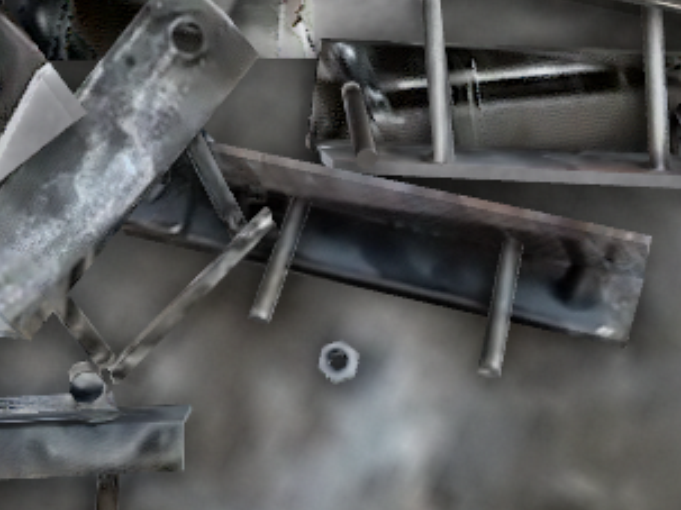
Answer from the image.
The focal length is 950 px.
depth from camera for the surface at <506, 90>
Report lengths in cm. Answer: 37.4 cm
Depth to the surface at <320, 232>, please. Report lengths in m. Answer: 0.364 m
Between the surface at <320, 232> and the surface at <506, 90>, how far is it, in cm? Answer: 9.2 cm
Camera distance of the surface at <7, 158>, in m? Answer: 0.314 m
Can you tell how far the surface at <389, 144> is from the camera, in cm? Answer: 36.9 cm
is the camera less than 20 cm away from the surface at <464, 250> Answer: nope
